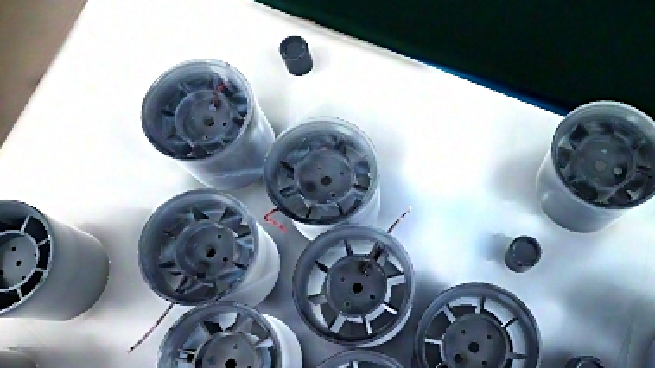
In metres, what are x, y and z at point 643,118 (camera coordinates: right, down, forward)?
(0.155, -0.033, 0.241)

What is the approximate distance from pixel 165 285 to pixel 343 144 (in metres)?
0.11

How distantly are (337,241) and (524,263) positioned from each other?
9.7 cm

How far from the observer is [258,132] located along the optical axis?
0.29 metres

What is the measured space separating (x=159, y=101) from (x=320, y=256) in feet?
0.39

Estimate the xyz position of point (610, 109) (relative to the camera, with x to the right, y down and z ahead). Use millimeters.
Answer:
(142, -38, 248)

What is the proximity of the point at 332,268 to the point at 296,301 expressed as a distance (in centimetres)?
2.4

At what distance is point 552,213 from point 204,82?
0.20 m

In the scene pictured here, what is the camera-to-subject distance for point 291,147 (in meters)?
0.28

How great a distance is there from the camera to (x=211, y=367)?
25.4cm

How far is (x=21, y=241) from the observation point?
291 millimetres

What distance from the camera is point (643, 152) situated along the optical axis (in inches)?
9.83

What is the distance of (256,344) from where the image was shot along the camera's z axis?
246mm

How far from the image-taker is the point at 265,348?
0.856 ft

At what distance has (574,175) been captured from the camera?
245 millimetres

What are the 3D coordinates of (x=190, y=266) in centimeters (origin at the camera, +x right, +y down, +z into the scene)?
(-6.6, 4.2, 27.2)

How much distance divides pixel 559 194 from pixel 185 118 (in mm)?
201

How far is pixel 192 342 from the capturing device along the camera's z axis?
264 mm
